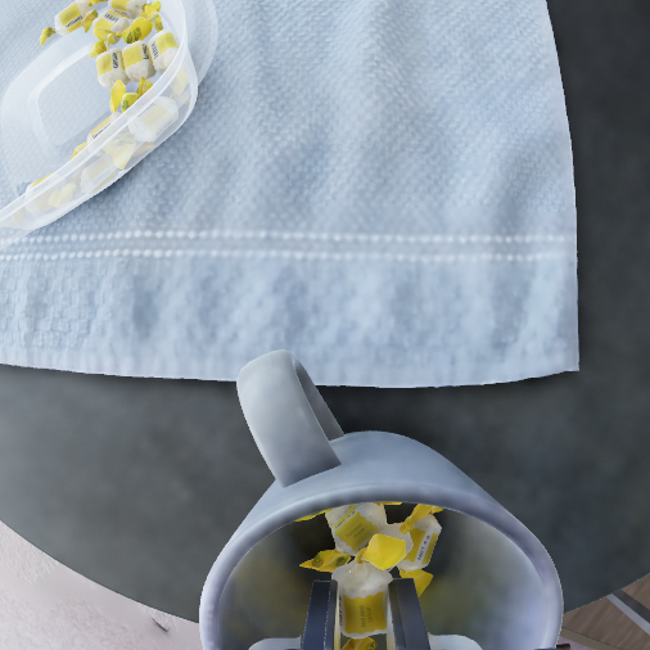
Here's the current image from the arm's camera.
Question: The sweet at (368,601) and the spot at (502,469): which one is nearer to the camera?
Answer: the sweet at (368,601)

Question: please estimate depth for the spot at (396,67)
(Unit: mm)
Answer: roughly 199 mm

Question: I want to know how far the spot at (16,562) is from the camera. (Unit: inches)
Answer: roughly 38 in

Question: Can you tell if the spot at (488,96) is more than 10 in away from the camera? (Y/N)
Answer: N

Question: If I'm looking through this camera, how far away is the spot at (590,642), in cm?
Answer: roughly 88 cm

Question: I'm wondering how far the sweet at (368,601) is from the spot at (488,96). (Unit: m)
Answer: roughly 0.22 m

